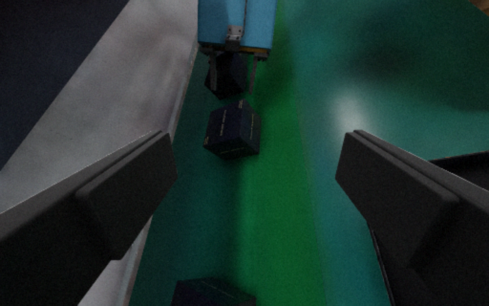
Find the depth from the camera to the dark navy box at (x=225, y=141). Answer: Approximately 13.0 inches.
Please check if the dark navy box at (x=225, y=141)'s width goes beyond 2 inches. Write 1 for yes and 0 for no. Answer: 1
